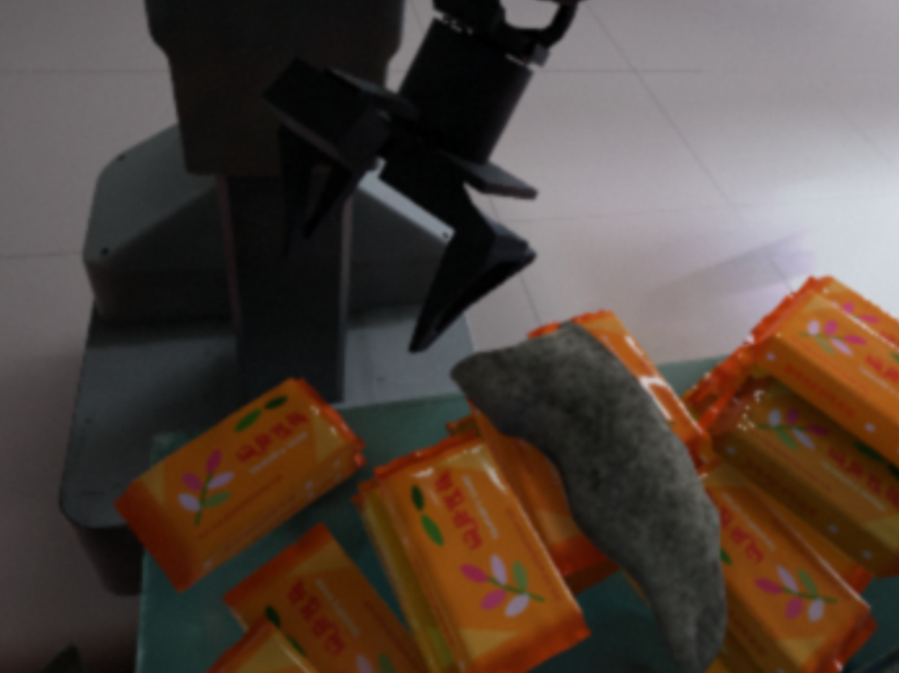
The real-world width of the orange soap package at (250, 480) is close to 6.7 cm.
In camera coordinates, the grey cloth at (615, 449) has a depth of 40.7 cm.
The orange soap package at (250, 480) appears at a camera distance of 41.9 cm.
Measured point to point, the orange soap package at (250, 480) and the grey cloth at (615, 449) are 20.8 cm apart.
